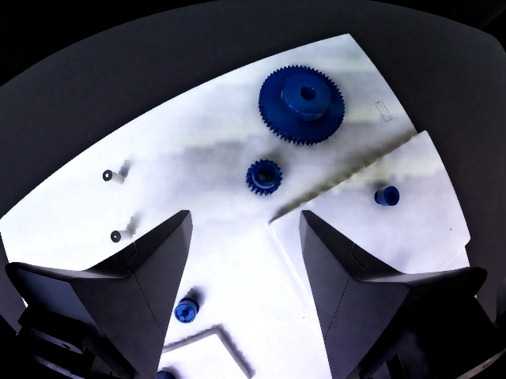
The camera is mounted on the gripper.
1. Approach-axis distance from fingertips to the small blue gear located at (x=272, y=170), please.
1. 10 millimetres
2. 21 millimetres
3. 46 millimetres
3. 46 millimetres
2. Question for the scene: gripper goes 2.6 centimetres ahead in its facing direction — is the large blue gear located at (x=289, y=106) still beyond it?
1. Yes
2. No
1. Yes
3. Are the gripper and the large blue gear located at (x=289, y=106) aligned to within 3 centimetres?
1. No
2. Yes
1. No
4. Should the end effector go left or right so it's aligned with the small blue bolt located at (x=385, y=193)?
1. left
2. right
2. right
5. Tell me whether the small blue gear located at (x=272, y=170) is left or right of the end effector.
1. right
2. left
1. right
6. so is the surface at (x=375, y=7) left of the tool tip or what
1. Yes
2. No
2. No
